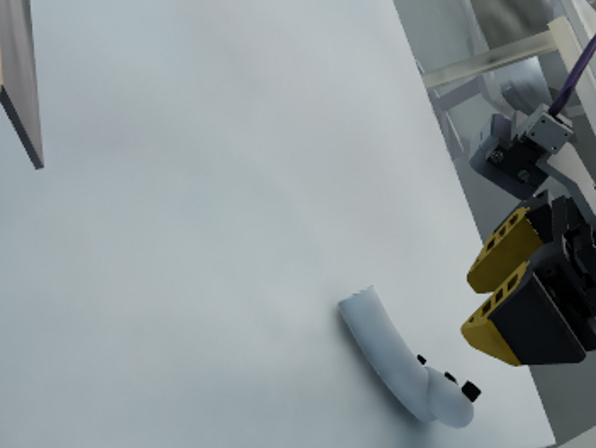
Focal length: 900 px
the white curved cylinder at pixel (x=364, y=321) distance from viewpoint (cm): 62.1
point (x=491, y=306) distance from lens (cm): 51.4
point (x=500, y=260) distance from viewpoint (cm): 57.8
measured distance the white curved cylinder at pixel (x=364, y=321) to point (x=55, y=309) (cm): 25.9
depth of point (x=416, y=403) (cm): 63.6
point (x=55, y=309) depth (from camera) (cm): 41.9
greater camera distance (point (x=219, y=318), point (x=498, y=374)): point (x=498, y=374)
